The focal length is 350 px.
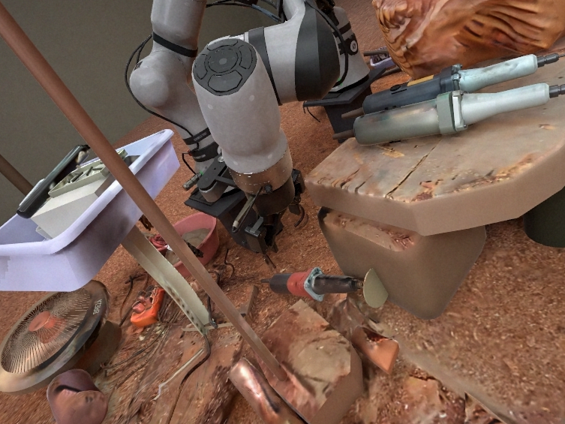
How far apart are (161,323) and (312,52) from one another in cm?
92.4

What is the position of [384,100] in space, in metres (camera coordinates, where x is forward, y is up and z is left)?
(0.695, 0.225, -0.205)

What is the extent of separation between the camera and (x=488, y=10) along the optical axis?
2.127 feet

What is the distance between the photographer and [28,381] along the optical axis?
0.885m

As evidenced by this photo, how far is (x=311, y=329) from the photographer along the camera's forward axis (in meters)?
0.674

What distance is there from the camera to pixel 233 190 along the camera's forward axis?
998mm

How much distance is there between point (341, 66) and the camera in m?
1.199

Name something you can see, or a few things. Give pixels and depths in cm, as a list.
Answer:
- brown pole (36, 64): 32.4 cm
- reddish-brown cylinder (89, 405): 80.9 cm

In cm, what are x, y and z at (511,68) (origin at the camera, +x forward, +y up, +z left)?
(58.1, 24.1, -38.5)

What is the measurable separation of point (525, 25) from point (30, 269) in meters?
0.937

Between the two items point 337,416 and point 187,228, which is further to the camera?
point 187,228

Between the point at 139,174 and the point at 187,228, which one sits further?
the point at 187,228

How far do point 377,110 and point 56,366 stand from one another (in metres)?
1.000

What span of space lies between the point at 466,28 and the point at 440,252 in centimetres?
45.4

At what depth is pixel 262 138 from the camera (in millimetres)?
396

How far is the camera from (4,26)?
30.6cm

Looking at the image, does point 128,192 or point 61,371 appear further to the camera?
point 61,371

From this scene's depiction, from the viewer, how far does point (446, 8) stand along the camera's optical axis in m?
0.662
